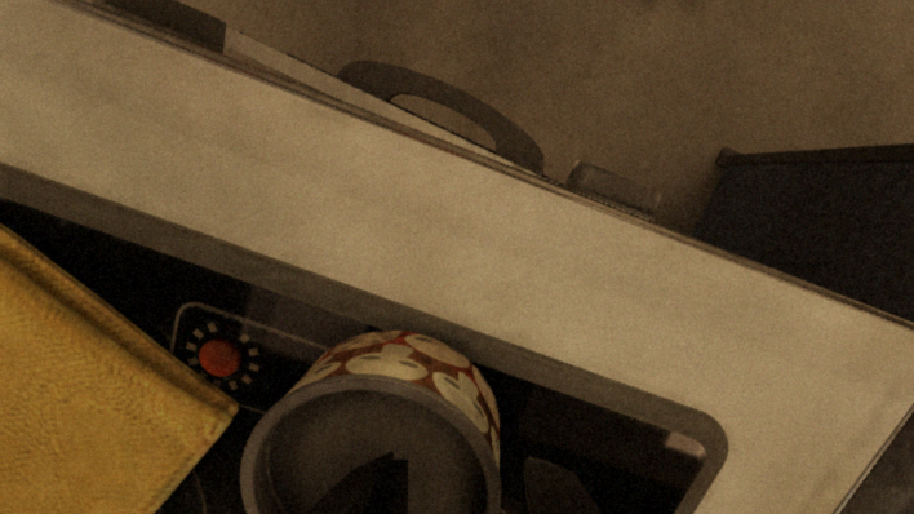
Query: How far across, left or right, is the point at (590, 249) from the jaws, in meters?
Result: right 0.036 meters
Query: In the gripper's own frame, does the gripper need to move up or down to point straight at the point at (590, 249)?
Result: up
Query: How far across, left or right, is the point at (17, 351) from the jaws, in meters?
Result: left 0.122 meters
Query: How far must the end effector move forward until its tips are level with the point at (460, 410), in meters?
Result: 0.005 meters
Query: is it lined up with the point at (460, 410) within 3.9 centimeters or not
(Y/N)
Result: Y
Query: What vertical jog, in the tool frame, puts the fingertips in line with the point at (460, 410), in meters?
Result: up 0.021 meters
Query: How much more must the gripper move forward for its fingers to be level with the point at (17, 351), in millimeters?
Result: 22 millimeters
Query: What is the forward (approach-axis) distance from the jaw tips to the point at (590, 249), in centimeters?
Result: 3.1 centimeters
